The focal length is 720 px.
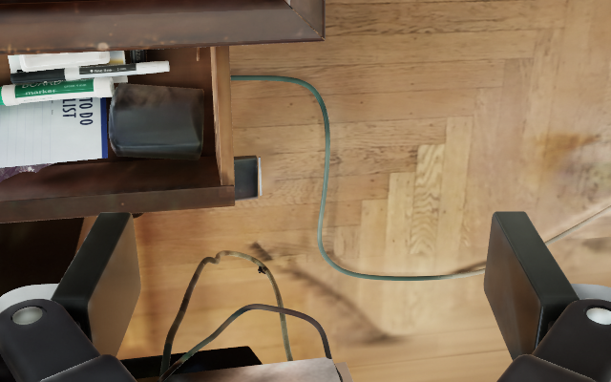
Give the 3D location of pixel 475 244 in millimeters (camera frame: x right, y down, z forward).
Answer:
(341, 106, 1445)

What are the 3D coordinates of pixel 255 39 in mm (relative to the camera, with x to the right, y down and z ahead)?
(-36, -109, 523)

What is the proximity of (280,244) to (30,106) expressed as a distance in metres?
0.773

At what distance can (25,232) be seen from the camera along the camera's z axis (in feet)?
3.124

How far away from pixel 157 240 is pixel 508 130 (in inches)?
26.97

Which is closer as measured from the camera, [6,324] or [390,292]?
[6,324]

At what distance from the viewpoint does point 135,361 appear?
2.239ft

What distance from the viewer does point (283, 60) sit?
4.047 feet

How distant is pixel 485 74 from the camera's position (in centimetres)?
130.9

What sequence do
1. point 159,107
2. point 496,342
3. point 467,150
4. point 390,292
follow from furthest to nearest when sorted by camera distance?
point 496,342
point 390,292
point 467,150
point 159,107

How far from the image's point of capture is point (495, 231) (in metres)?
0.158

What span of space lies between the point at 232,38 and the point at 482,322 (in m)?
1.155

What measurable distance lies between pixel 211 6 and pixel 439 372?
121.2 centimetres

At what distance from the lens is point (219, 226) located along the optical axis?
1.331m

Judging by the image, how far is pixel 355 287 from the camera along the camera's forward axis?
143.4cm

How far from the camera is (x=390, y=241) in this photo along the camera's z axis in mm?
1407

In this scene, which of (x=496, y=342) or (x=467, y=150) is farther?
(x=496, y=342)
